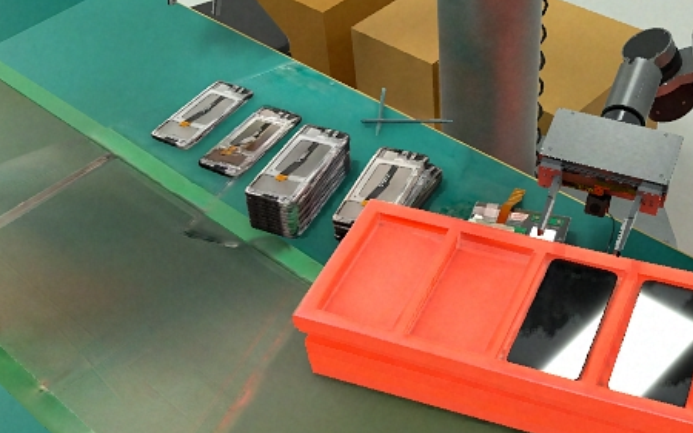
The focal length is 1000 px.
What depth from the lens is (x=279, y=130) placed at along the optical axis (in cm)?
151.7

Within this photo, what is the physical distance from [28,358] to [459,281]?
21.04 inches

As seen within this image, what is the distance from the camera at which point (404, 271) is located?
114.9 centimetres

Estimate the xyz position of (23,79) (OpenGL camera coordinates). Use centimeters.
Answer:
(-53.9, 22.9, -169.9)

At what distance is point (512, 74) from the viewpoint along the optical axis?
152.7 centimetres

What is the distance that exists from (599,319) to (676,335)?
0.261 feet

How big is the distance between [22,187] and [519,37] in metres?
0.764

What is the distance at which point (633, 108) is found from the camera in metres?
1.150

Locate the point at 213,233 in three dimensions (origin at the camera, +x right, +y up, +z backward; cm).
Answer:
(-18.1, -2.3, -136.7)

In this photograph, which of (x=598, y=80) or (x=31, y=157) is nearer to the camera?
(x=31, y=157)

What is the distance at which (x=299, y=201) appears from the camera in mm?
1316

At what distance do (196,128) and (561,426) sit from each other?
762mm

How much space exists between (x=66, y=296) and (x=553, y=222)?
2.075 feet

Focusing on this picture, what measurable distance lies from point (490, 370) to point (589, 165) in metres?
0.264

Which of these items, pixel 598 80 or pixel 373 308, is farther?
pixel 598 80

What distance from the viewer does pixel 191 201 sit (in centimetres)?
141.8

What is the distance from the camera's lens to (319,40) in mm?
2554

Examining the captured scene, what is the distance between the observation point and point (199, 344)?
1.217m

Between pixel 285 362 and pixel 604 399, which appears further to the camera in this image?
pixel 285 362

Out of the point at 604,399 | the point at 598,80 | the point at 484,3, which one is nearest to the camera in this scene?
the point at 604,399

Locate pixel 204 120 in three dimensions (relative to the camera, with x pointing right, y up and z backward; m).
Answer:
(-0.219, 0.146, -1.553)

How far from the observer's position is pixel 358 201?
1327mm

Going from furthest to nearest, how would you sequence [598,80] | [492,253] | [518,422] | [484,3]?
[598,80] → [484,3] → [492,253] → [518,422]
